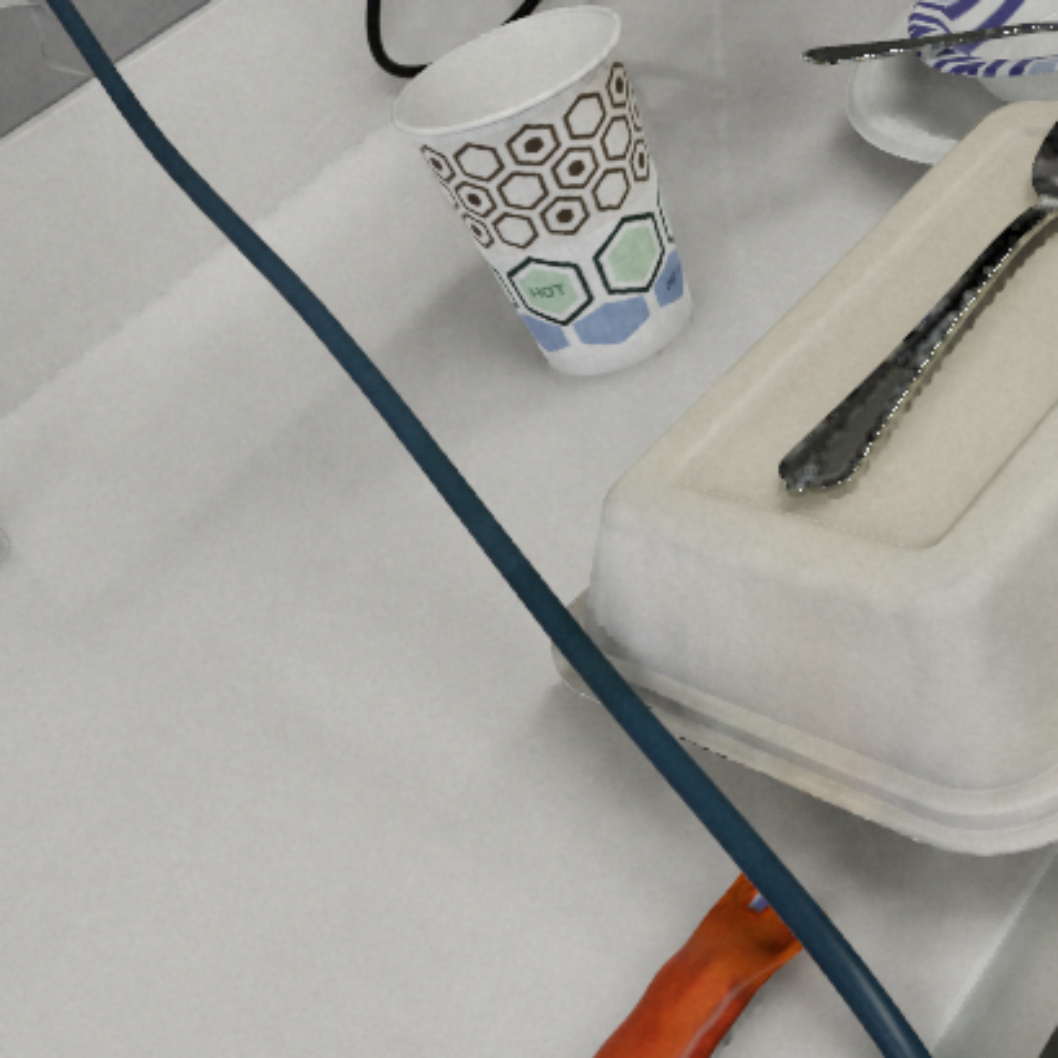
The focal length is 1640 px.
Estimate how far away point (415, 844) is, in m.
0.440
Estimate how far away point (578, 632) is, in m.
0.408
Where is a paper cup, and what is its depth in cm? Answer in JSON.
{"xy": [593, 291], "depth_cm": 58.6}
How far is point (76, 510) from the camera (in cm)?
68.6
